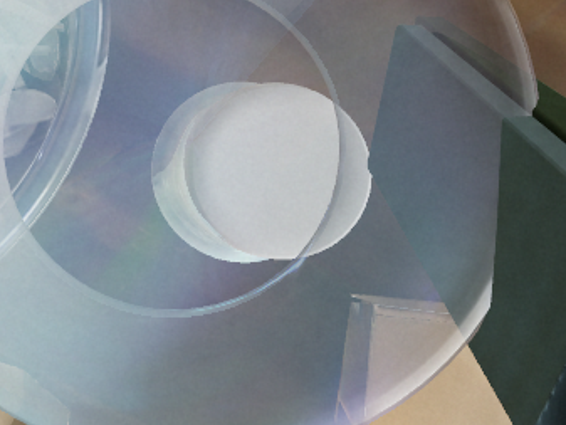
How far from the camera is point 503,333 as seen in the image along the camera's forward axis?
5.8 centimetres

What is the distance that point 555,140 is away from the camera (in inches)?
2.11

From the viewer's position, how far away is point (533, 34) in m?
0.422

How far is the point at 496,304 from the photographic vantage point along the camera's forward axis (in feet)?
0.193

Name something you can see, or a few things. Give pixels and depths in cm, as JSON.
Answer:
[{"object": "clear plastic cup", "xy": [294, 113], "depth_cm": 5.4}]

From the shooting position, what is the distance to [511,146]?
5.5 cm

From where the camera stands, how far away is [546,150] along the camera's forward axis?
0.170 ft

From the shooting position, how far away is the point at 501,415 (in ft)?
1.226
